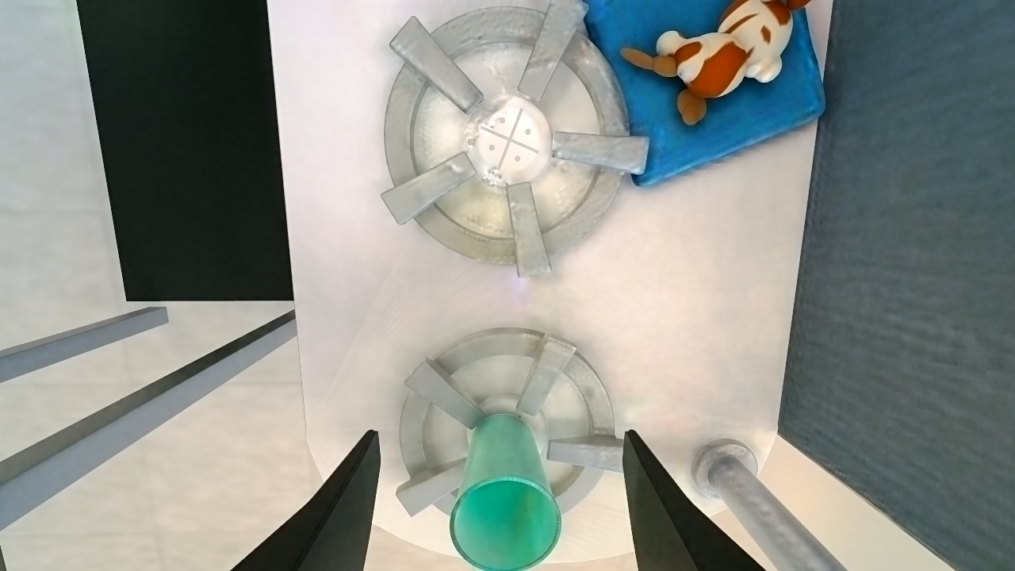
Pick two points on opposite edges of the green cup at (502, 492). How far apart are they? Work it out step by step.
Physical size ≈ 4.1 cm
Edges: (458, 492), (551, 492)
Size in the image = 551 − 458 = 93 px
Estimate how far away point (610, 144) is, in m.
0.210
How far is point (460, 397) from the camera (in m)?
0.233
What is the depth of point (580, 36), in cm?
21.3
